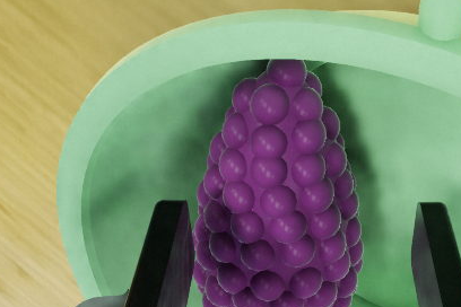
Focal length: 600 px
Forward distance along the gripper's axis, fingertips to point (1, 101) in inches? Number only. 3.3
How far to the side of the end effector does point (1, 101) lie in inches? 4.7 left
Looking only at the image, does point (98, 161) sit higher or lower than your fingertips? higher
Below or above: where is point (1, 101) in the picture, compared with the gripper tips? above
